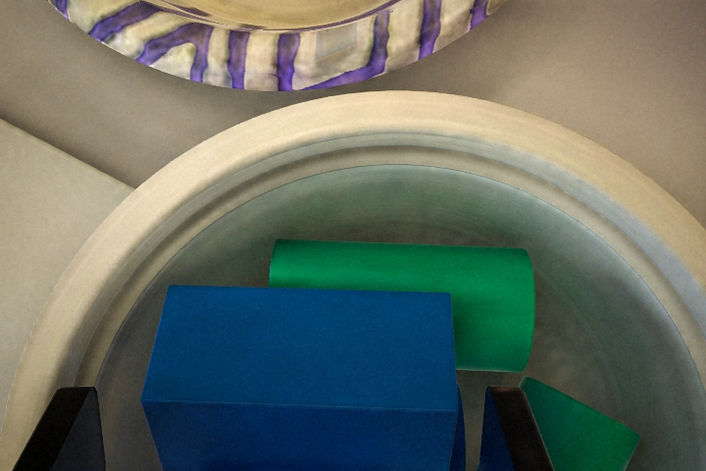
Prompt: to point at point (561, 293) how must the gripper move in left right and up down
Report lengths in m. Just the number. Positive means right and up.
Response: (0.065, 0.003)

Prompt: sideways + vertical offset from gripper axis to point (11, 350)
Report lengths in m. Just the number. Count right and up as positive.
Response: (-0.075, -0.014)

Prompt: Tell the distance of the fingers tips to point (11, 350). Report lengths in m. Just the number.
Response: 0.088

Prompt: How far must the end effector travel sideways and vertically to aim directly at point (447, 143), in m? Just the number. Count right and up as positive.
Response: (0.031, 0.048)

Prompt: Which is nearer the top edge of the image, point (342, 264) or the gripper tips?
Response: Point (342, 264).

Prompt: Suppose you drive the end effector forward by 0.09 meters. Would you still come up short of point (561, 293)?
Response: No.

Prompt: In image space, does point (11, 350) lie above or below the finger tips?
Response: Above.

